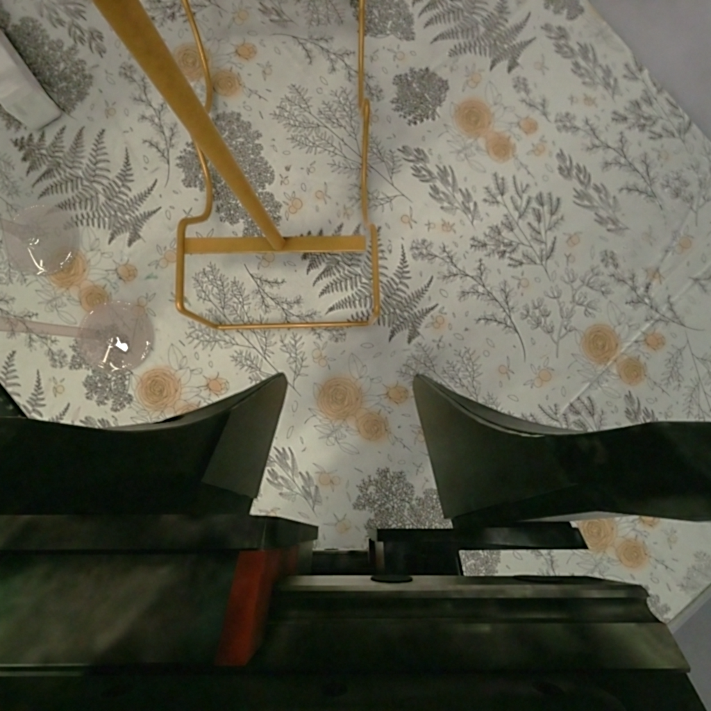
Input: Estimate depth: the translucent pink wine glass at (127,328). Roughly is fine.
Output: 21 cm
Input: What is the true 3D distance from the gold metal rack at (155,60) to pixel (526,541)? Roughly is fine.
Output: 17 cm
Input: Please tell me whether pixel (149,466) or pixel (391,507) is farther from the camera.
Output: pixel (391,507)
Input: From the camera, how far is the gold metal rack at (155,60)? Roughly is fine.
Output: 6 cm
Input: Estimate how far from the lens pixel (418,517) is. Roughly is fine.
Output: 22 cm
